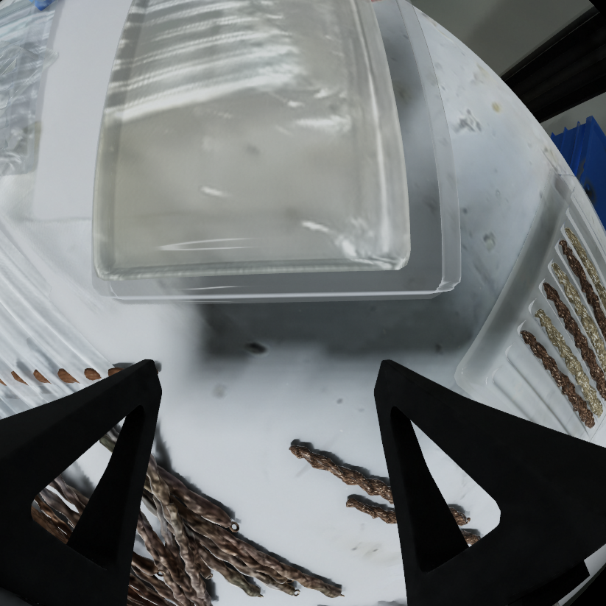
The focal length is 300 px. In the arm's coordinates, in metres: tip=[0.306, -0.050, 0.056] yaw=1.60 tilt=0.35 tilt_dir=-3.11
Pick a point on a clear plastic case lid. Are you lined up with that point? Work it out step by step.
Clear plastic case lid: pixel (259, 142)
Spot straight below the gripper: (268, 345)
Gap right in the image ≈ -0.003 m
Gap up in the image ≈ 0.079 m
Image right, in the arm's axes = (cos(yaw), sin(yaw)) = (cos(1.60), sin(1.60)) = (-0.029, 1.000)
Image up, in the arm's axes = (-sin(yaw), cos(yaw)) = (-1.000, -0.029)
Move = gap right * image right + gap up * image up = -0.003 * (-0.029, 1.000) + 0.079 * (-1.000, -0.029) = (-0.079, -0.005) m
Goal = tip + move = (0.306, -0.050) + (-0.079, -0.005) = (0.227, -0.055) m
Length of the move = sqrt((-0.079)^2 + (-0.005)^2) = 0.079 m
Lined up (within 0.02 m)? 0.079 >= 0.02, so no
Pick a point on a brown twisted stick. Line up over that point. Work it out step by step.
Brown twisted stick: pixel (581, 274)
Spot straight below the gripper: (268, 345)
Gap right in the image ≈ 0.188 m
Gap up in the image ≈ 0.035 m
Image right, in the arm's axes = (cos(yaw), sin(yaw)) = (cos(1.60), sin(1.60)) = (-0.029, 1.000)
Image up, in the arm's axes = (-sin(yaw), cos(yaw)) = (-1.000, -0.029)
Move = gap right * image right + gap up * image up = 0.188 * (-0.029, 1.000) + 0.035 * (-1.000, -0.029) = (-0.040, 0.187) m
Goal = tip + move = (0.306, -0.050) + (-0.040, 0.187) = (0.266, 0.137) m
Length of the move = sqrt((-0.040)^2 + 0.187^2) = 0.191 m
Lined up already (within 0.02 m)? 0.191 >= 0.02, so no
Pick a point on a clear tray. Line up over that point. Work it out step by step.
Clear tray: pixel (9, 148)
Spot straight below the gripper: (268, 345)
Gap right in the image ≈ -0.139 m
Gap up in the image ≈ 0.102 m
Image right, in the arm's axes = (cos(yaw), sin(yaw)) = (cos(1.60), sin(1.60)) = (-0.029, 1.000)
Image up, in the arm's axes = (-sin(yaw), cos(yaw)) = (-1.000, -0.029)
Move = gap right * image right + gap up * image up = -0.139 * (-0.029, 1.000) + 0.102 * (-1.000, -0.029) = (-0.098, -0.142) m
Goal = tip + move = (0.306, -0.050) + (-0.098, -0.142) = (0.208, -0.192) m
Length of the move = sqrt((-0.098)^2 + (-0.142)^2) = 0.173 m
Lined up already (within 0.02 m)? 0.173 >= 0.02, so no
